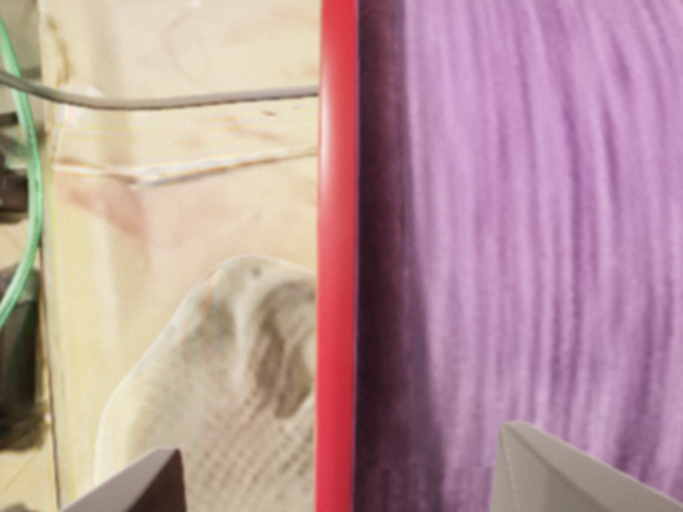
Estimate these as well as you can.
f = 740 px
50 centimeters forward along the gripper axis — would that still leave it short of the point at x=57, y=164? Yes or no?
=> no
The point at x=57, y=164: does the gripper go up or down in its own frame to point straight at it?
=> down
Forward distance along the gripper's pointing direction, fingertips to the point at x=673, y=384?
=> about 3.3 centimeters
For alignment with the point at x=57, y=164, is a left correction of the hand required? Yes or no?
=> yes
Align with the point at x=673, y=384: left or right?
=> right
